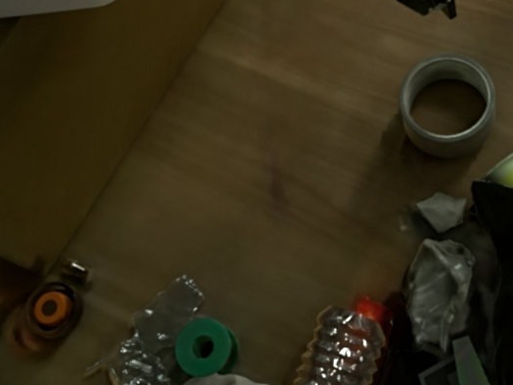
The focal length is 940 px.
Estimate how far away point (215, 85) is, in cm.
94.6
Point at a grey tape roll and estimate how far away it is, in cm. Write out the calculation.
Position in the image: (438, 70)
Edge pixels: (447, 54), (447, 158)
Span in the image = 158 − 54 = 104 px
Real span ≈ 9.7 cm
Distance from the camera = focal length × real span / span in the image = 940 × 9.7 / 104 = 87.7 cm
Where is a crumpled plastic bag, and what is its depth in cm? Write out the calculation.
Position in the image: (441, 274)
Edge pixels: (418, 351), (446, 240)
Span in the image = √((446 − 418)² + (351 − 240)²) = 114 px
Real span ≈ 10.1 cm
Distance from the camera = focal length × real span / span in the image = 940 × 10.1 / 114 = 83.3 cm
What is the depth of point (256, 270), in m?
0.862
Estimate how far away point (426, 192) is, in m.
0.874
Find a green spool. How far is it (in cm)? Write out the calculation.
Position in the image: (205, 331)
Edge pixels: (175, 347), (238, 347)
Span in the image = 238 − 175 = 63 px
Real span ≈ 5.6 cm
Distance from the camera = focal length × real span / span in the image = 940 × 5.6 / 63 = 83.6 cm
